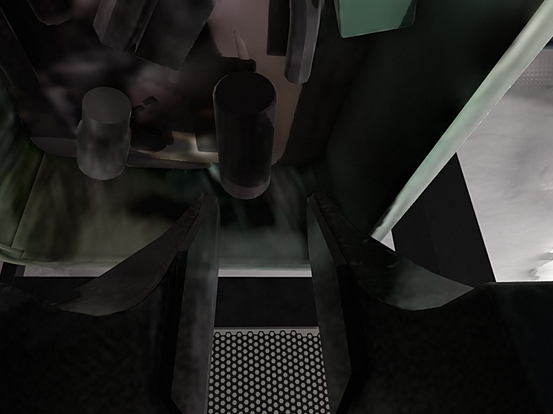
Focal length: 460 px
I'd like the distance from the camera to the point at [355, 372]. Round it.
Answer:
8 cm.
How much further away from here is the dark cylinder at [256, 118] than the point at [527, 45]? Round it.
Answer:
4 cm.
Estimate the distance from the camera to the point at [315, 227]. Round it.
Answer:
12 cm.
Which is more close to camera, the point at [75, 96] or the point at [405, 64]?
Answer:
The point at [405, 64].
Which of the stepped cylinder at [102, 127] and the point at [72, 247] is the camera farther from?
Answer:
The point at [72, 247].
